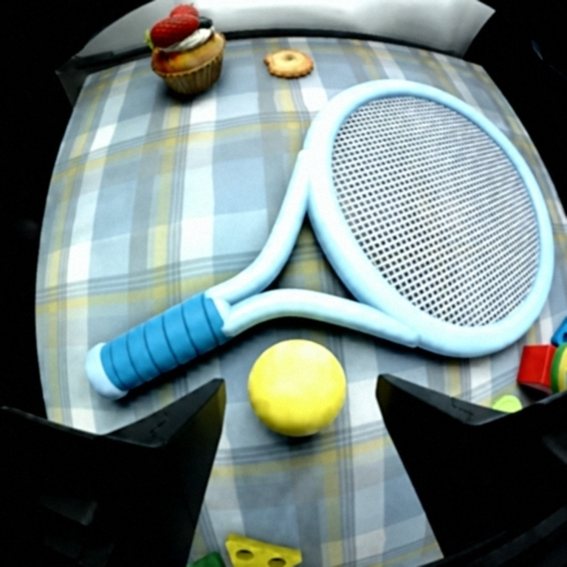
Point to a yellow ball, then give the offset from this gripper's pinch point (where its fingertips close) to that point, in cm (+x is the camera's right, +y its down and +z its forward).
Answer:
(300,389), offset (-0.1, 0.1, 0.4)

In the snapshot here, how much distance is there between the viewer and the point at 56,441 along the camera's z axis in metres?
0.03

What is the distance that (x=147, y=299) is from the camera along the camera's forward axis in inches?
6.23

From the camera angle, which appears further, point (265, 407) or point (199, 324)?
point (199, 324)

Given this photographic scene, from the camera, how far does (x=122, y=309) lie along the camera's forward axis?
156 mm

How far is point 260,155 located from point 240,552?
0.895ft

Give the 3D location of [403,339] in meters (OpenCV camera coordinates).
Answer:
(0.066, 0.031, 0.143)

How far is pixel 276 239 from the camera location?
14.8 centimetres

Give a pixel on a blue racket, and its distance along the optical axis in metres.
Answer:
[119,362], 0.125 metres

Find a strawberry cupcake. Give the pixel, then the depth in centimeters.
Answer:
(186, 32), 13.5 centimeters

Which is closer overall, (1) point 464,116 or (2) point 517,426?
(2) point 517,426

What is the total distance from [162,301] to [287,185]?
10.8cm

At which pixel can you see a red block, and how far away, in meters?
(537,355), 0.143 meters

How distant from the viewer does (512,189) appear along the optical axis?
17.9 centimetres

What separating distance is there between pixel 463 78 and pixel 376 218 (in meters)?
0.26

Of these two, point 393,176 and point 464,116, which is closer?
point 393,176

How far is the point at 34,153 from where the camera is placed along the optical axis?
1.503ft

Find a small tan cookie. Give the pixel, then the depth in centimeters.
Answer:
(295, 66), 19.2 centimeters

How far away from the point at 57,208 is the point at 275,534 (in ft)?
0.93

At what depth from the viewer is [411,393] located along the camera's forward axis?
0.08 m

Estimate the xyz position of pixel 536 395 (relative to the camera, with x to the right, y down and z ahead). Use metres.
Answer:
(0.210, 0.093, 0.155)

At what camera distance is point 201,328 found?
5.21 inches

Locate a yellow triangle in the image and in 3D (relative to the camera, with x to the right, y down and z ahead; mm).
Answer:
(261,551), at (-14, 169, 120)
